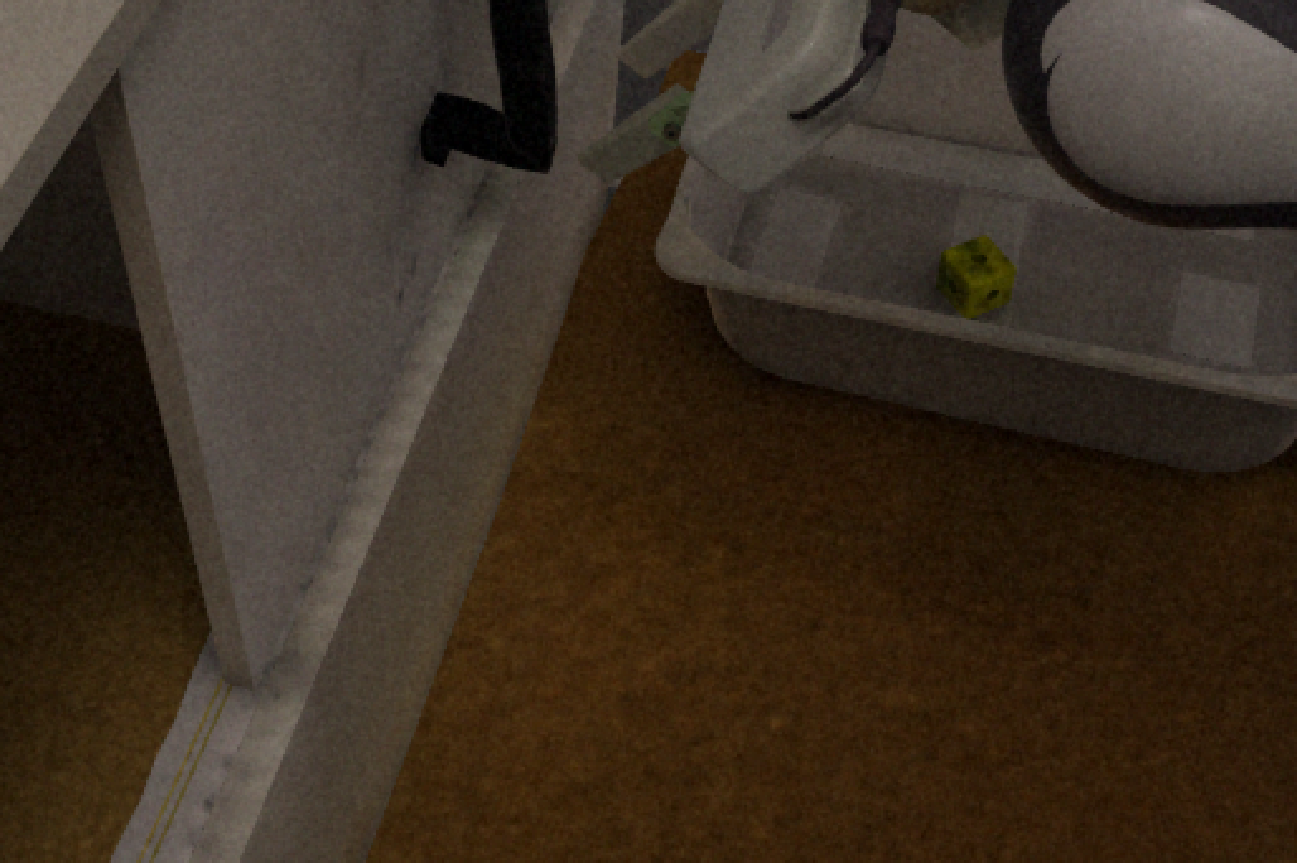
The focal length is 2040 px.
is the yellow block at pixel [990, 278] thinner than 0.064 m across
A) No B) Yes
B) Yes
